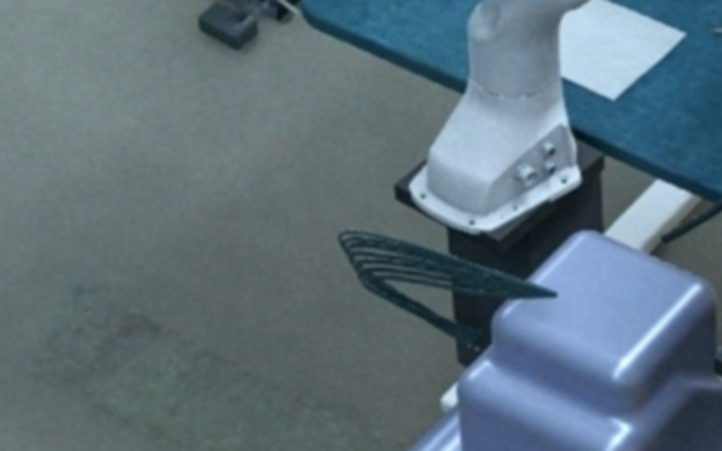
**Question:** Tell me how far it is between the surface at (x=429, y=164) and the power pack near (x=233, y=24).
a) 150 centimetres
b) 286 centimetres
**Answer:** a

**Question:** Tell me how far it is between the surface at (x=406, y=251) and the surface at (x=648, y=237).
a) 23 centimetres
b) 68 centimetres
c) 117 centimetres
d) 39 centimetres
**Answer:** c

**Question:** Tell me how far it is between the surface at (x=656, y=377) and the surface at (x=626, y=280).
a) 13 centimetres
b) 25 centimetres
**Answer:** a

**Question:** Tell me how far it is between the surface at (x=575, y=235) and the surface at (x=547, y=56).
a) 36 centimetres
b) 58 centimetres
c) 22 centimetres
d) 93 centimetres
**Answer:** c

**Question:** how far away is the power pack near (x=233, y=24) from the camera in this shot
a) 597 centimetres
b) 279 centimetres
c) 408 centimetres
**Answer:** a

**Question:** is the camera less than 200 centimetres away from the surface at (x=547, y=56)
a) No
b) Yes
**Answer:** a

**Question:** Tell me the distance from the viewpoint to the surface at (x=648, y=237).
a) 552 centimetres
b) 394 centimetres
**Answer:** a

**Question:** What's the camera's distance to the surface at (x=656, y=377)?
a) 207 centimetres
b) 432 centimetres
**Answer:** b

